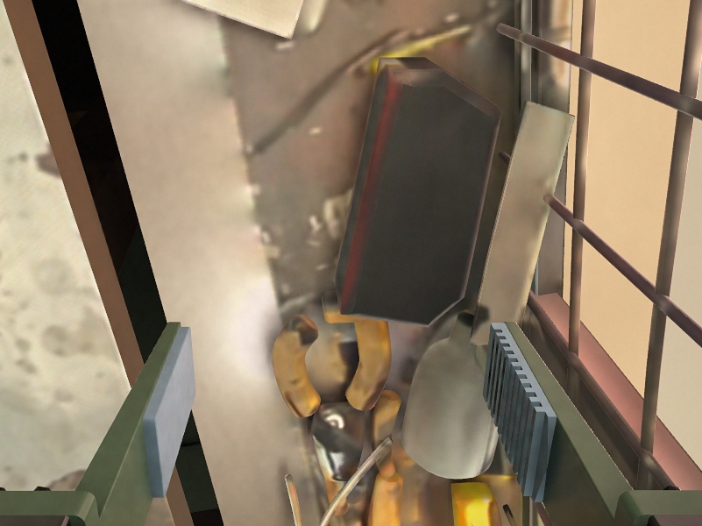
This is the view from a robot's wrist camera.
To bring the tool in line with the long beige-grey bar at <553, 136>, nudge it right.
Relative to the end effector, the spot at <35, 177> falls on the left.
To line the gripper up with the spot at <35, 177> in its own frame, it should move 93 mm to the left and 46 mm up.
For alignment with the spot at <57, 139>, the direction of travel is left.
